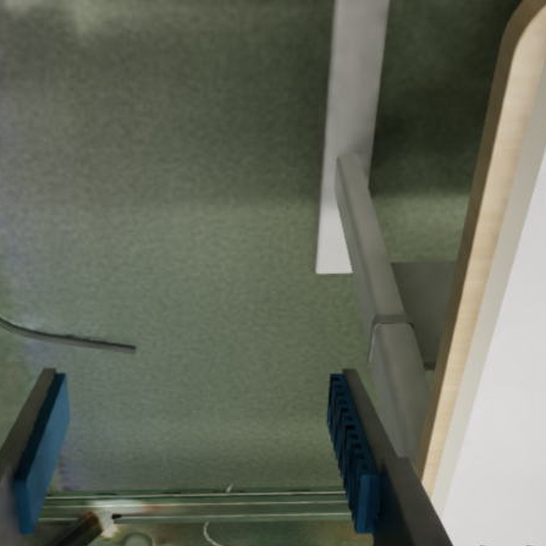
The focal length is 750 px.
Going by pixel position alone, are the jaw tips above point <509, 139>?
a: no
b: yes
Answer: a
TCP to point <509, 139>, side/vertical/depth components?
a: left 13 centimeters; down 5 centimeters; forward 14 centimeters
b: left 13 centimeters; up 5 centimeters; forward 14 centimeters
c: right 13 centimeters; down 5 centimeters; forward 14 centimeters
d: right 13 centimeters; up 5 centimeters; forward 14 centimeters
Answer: d
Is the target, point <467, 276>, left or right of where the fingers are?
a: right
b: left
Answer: a
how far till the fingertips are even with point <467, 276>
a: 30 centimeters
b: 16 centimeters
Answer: b
